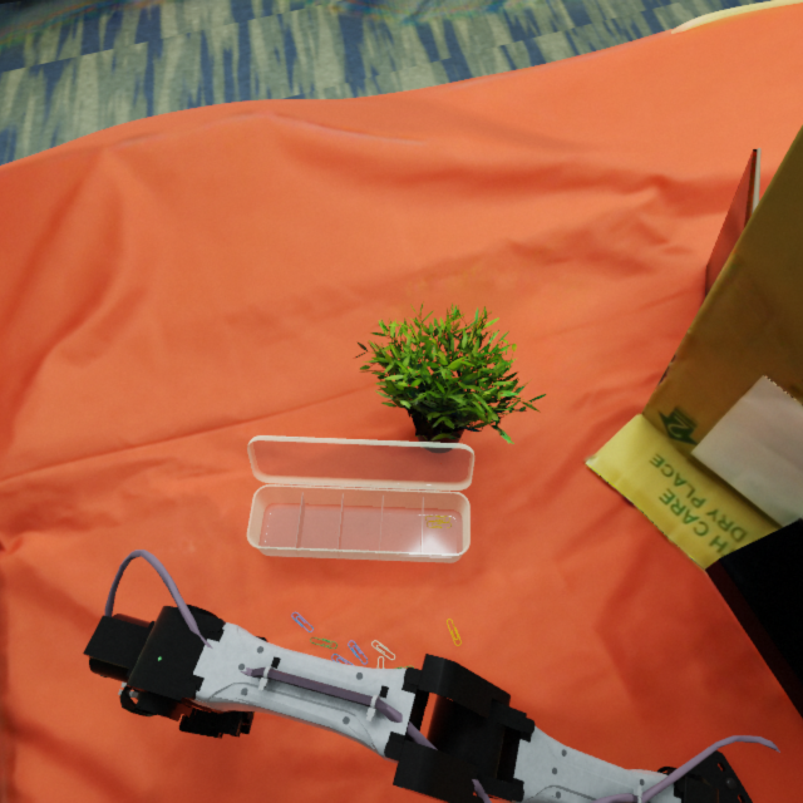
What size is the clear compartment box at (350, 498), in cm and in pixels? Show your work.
True span ≈ 28.7 cm
Edge pixels: (253, 495), (468, 503)
Span in the image = √((468 - 253)² + (503 - 495)²) = 215 px
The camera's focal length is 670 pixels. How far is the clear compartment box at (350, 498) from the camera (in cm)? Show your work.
Depth = focal length × true span / span in the image = 670 × 28.7 / 215 = 89.4 cm
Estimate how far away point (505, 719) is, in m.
0.545
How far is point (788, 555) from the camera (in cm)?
84.9
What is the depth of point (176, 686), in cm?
52.3
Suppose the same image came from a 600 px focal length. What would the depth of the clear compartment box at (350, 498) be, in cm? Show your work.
Depth = focal length × true span / span in the image = 600 × 28.7 / 215 = 80.1 cm
